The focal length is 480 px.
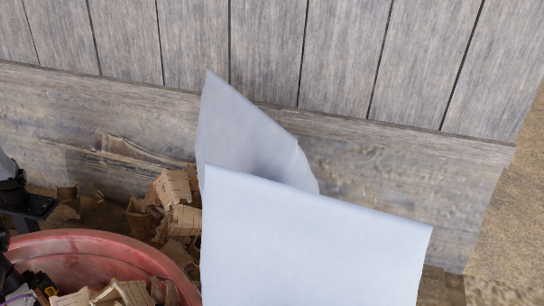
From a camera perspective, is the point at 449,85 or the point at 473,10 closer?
the point at 473,10

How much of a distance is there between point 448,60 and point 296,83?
398 millimetres

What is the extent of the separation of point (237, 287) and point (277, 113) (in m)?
0.616

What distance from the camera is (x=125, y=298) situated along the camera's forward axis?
100.8 centimetres

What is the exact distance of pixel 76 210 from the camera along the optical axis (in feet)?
5.242

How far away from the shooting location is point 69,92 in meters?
1.486

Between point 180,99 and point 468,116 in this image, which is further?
point 180,99

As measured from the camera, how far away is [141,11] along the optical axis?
4.249ft

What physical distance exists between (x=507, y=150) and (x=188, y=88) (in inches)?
35.72

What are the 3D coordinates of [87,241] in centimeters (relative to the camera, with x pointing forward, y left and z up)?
(122.5, 47.1, -22.6)

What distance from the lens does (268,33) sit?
1.257m

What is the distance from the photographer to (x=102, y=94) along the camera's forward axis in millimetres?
1462

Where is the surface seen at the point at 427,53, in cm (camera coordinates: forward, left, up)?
(119.9, -38.8, 24.8)

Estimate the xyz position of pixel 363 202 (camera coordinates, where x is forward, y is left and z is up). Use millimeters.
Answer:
(1500, -286, -156)

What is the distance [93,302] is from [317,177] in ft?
2.449

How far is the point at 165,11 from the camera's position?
1277mm

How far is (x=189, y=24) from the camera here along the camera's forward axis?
4.219 feet

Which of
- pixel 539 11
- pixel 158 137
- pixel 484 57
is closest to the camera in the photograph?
pixel 539 11

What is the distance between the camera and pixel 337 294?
803 mm

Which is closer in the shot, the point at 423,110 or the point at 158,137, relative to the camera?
the point at 423,110

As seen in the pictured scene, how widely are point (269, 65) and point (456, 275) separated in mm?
918

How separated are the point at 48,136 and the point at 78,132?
0.399 feet

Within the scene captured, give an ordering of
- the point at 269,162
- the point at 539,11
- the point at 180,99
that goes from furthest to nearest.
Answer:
the point at 180,99 > the point at 539,11 > the point at 269,162
